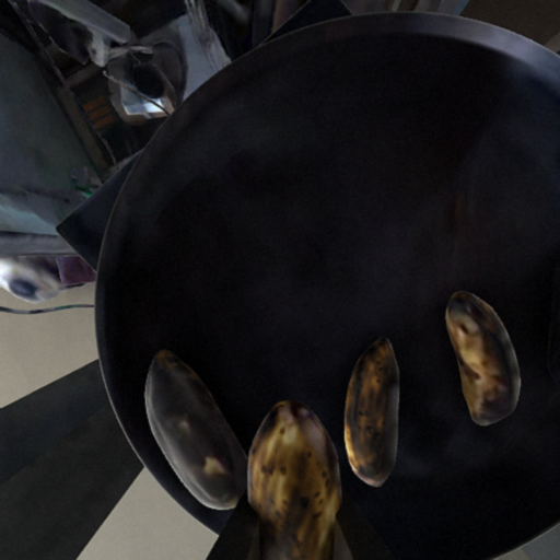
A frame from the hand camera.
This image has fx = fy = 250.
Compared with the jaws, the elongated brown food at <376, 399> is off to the right.
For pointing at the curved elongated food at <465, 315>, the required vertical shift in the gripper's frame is up.
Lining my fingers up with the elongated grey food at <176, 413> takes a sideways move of 5.7 cm to the left.
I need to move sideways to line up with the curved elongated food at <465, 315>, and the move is 8.8 cm to the right.
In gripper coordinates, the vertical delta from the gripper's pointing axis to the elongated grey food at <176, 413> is 0.7 cm up.
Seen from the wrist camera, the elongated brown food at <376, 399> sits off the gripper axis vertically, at 1.5 cm up.
